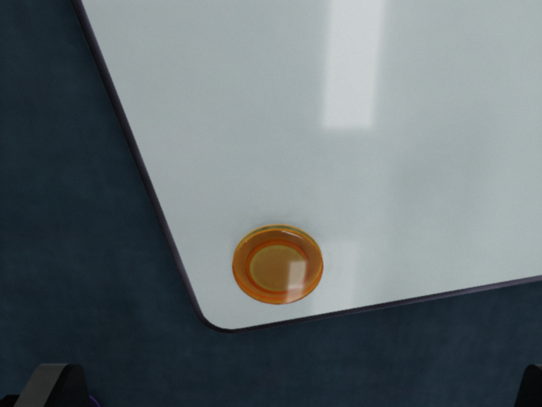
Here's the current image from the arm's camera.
How far do you reckon the spot at pixel (82,51) is from the spot at pixel (174,311)? [centimetres] Round it. Write numbers in words. -> Ten centimetres
Along the viewing direction, how far away is the spot at pixel (398,398)? [centimetres] Round it. Write numbers in words. -> Twenty centimetres
Say the depth of the spot at pixel (82,51). [centimetres] Round it. Write numbers in words. -> Fourteen centimetres
